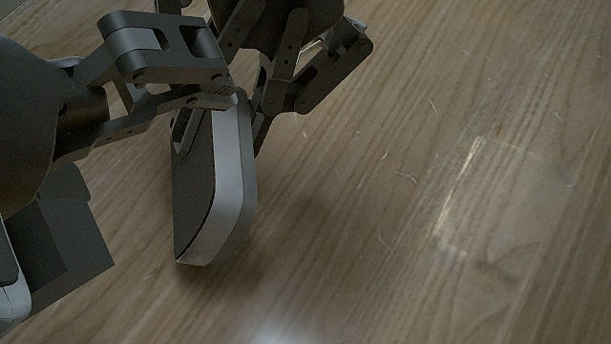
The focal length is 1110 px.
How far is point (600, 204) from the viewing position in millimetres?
715

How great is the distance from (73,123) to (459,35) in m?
0.451

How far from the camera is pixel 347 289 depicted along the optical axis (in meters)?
0.638

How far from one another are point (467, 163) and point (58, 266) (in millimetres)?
425

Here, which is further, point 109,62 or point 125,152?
point 125,152

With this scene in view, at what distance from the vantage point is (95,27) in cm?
76.6

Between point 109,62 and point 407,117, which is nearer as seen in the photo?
point 109,62

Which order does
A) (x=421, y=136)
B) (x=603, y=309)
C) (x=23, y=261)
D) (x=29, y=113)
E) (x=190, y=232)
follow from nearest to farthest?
(x=23, y=261)
(x=29, y=113)
(x=190, y=232)
(x=603, y=309)
(x=421, y=136)

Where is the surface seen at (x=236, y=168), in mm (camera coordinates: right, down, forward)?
(-38, -2, 604)

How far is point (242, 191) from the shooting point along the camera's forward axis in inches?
23.42

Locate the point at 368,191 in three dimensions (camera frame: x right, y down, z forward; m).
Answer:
(0.039, 0.012, 0.694)

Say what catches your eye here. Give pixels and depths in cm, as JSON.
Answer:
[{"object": "rounded rectangular slab", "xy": [209, 218], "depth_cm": 58.8}]

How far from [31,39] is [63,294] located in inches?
16.29

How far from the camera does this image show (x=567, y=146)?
2.460 ft

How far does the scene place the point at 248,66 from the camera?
29.93 inches

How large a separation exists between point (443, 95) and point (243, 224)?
22.9cm

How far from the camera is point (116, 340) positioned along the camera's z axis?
1.941ft

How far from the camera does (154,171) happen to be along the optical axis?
2.232 feet
